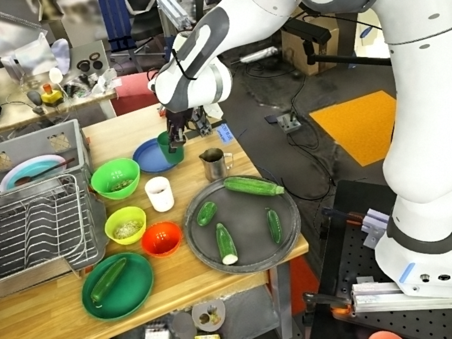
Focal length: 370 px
Grasp planning: width of the white mug?
Approx. 6.7 cm.
Any idea how far the bright green bowl at 121,166 is from the large green zucchini at 259,189?
Approx. 48.2 cm.
How far from the dark green cup at 171,158 is the white mug at 160,203?
Approx. 13.7 cm.
